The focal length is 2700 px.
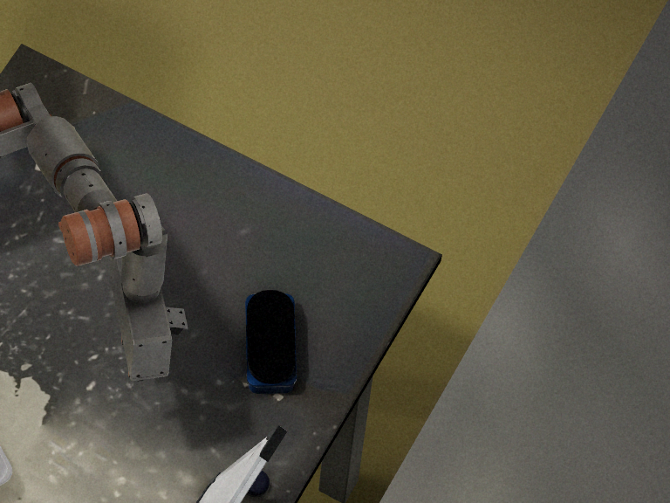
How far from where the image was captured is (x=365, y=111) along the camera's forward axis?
431.7 centimetres

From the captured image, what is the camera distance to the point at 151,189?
3408 mm

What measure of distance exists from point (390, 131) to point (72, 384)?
3.763 feet

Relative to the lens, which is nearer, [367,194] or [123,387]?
[123,387]

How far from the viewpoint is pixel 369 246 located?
3387 mm

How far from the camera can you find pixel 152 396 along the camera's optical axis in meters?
3.289

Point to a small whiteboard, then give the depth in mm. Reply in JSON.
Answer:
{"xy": [233, 488], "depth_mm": 2989}

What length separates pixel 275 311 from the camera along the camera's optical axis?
3.289 m

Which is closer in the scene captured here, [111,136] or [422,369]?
[111,136]

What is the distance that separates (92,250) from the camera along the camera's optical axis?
9.433 ft

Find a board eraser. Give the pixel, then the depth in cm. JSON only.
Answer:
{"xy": [268, 348], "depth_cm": 326.8}

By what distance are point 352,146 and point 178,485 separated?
1160 mm

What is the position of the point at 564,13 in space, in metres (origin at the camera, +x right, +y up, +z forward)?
(0.375, 0.388, 4.409)

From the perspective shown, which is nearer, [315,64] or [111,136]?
[111,136]

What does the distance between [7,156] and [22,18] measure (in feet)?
3.222

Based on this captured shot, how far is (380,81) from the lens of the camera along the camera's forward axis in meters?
4.341

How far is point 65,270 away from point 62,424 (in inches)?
8.10

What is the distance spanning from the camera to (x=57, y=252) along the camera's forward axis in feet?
11.041

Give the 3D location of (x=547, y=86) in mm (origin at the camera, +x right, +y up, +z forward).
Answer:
(342, 266, 4350)
